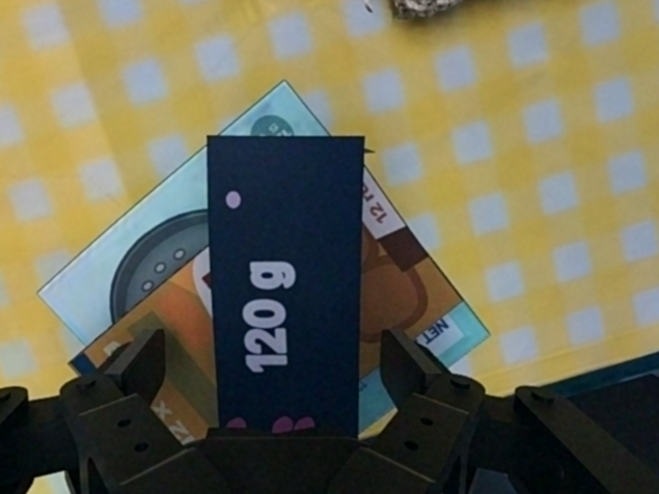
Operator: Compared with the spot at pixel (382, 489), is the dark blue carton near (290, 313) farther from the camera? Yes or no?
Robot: Yes.
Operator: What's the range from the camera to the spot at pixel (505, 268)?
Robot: 303 millimetres.
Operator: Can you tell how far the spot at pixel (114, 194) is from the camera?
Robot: 242 millimetres.
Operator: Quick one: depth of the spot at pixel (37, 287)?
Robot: 244 millimetres.
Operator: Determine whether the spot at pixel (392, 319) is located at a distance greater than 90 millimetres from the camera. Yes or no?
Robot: Yes.
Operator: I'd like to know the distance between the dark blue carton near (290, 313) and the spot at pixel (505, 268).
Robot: 236 millimetres.
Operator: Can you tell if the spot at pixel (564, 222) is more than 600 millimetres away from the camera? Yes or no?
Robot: No.
